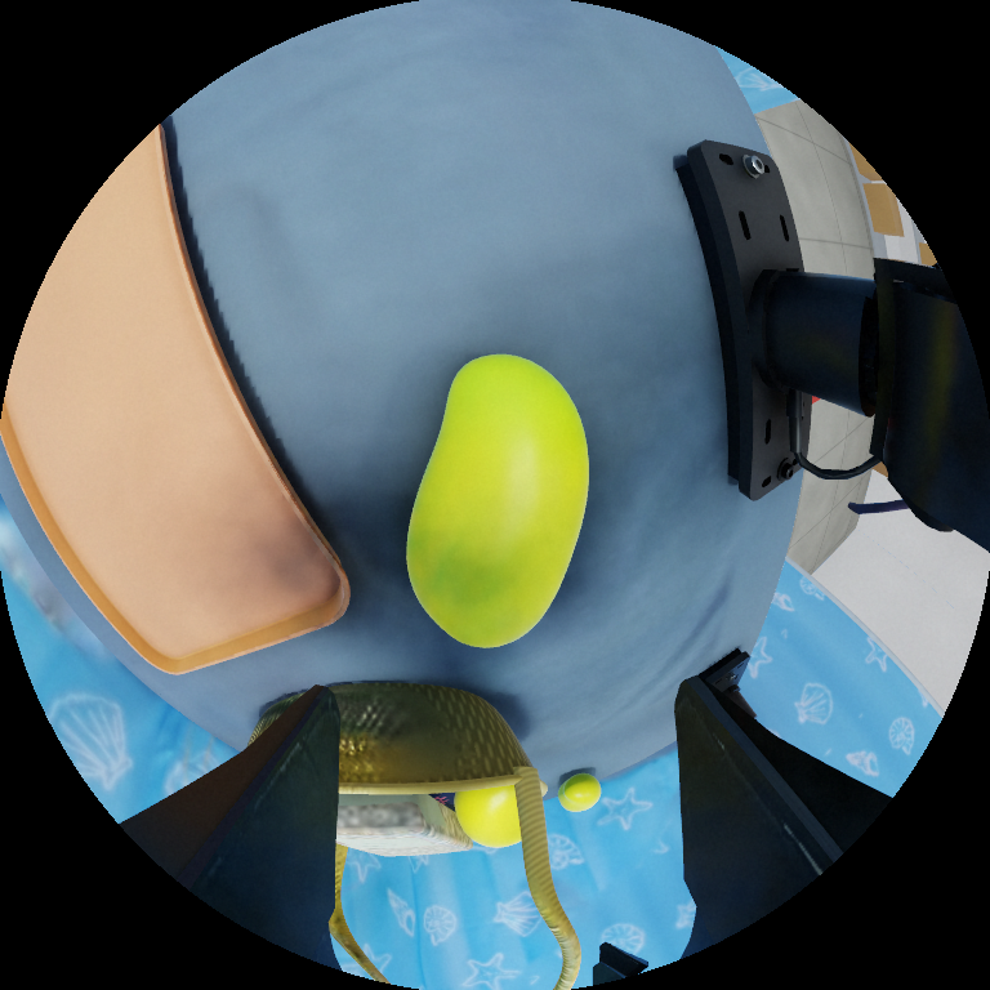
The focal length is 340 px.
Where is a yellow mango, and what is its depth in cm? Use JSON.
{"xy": [503, 436], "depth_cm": 9.5}
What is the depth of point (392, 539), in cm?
15.4
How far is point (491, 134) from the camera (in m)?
0.083
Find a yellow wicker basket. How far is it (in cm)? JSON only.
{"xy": [445, 752], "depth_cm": 16.1}
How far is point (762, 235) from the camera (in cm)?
9.6
